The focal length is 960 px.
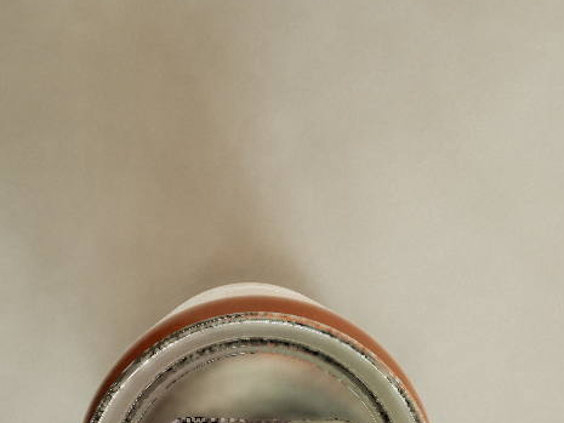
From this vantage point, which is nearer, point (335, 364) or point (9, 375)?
point (335, 364)

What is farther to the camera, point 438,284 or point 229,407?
point 438,284

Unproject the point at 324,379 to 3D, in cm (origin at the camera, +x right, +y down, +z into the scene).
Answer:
(0.6, 2.5, 14.3)

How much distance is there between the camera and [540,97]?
0.813ft

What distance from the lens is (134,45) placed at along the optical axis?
244 millimetres

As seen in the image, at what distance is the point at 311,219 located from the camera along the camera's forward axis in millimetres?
243

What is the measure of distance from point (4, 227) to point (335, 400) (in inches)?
4.99

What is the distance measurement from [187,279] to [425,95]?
3.00 inches

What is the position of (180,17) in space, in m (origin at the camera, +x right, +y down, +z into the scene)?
(-0.026, -0.049, 0.245)

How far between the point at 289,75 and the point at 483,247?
0.066 metres

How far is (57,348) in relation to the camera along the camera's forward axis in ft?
0.784

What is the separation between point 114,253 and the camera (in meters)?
0.241

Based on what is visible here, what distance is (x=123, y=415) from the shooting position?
142mm

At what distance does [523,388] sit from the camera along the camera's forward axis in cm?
24.4

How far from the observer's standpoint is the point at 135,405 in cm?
14.3

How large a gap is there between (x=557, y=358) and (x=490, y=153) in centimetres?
5.4

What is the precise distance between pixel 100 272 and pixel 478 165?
0.099 m

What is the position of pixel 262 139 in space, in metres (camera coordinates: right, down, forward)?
(-0.005, -0.018, 0.244)

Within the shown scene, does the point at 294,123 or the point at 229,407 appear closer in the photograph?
the point at 229,407

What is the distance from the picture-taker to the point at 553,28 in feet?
0.816

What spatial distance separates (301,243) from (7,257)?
0.242ft
